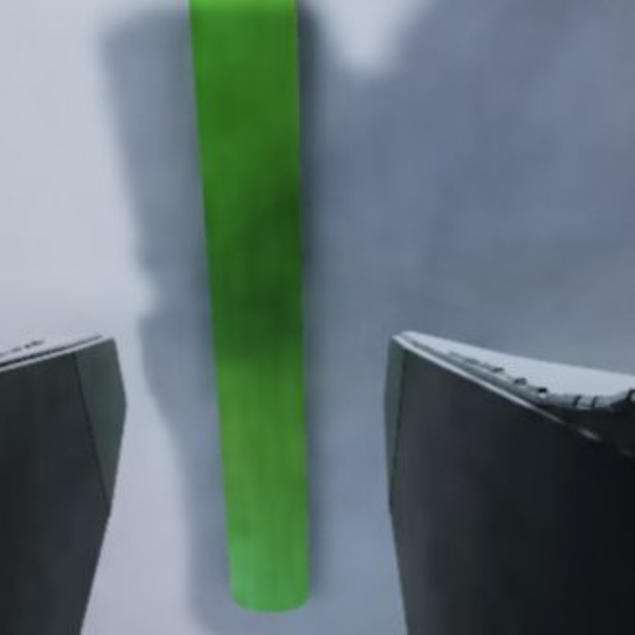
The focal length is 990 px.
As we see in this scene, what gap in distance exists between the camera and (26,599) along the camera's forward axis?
3.17 inches

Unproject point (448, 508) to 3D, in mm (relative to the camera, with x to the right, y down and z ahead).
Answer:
(9, 13, 72)

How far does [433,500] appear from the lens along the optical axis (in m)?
0.079

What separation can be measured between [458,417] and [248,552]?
0.294ft

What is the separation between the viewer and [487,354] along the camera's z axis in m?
0.077

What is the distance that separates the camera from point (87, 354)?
0.095 metres

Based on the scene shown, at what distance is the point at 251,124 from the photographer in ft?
0.323

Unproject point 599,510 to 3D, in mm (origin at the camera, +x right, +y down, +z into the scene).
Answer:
(11, 7, 40)

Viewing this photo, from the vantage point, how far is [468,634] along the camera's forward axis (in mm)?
67

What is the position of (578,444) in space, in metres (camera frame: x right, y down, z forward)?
(0.011, 0.005, 0.042)

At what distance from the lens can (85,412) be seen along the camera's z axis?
0.312 feet

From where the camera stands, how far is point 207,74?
0.094 m

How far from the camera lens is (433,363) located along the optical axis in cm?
7.6
